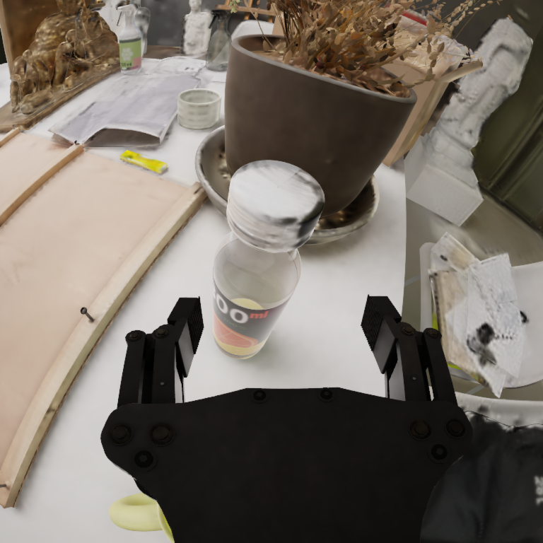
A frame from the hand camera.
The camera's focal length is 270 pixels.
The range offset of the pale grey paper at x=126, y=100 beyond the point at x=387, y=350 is 37.7 cm.
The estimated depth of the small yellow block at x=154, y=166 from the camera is 36.8 cm.
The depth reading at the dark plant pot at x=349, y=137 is 23.2 cm.
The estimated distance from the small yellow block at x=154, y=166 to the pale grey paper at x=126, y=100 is 28.2 cm.
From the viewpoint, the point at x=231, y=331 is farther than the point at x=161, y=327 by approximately 9.7 cm.
